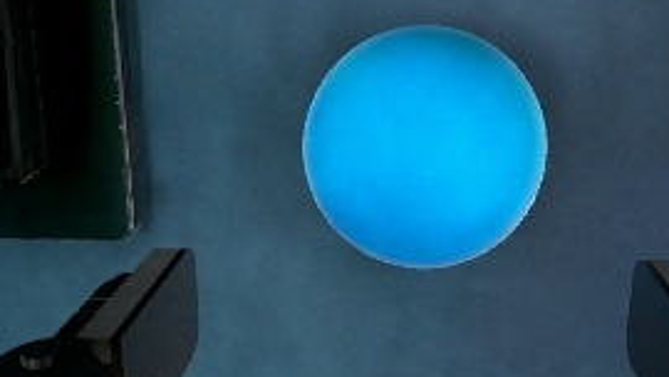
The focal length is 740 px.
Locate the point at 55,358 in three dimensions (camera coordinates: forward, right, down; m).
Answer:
(0.105, -0.036, 0.022)

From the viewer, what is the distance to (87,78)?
22.3 cm

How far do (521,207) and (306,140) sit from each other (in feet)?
0.183

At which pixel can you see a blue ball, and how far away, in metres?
[422, 107], 0.164 metres

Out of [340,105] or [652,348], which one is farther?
[340,105]

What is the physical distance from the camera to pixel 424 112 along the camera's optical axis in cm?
16.3

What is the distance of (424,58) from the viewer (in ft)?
0.556

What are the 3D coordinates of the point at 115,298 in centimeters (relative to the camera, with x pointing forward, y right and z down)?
(12.5, -3.5, 1.7)

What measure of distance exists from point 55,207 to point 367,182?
11.4 centimetres

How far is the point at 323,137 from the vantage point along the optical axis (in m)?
0.177

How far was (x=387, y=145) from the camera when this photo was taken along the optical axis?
16.5 cm

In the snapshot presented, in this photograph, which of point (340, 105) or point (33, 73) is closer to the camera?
point (340, 105)

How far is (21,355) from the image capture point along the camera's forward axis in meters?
0.104

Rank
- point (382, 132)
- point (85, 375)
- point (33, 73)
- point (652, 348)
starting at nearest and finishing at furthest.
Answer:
point (85, 375) < point (652, 348) < point (382, 132) < point (33, 73)

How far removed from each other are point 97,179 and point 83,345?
0.130 metres

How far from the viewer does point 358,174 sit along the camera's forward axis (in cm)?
17.0

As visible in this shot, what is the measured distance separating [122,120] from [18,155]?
2.9 cm

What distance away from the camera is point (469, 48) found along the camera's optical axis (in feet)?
0.570
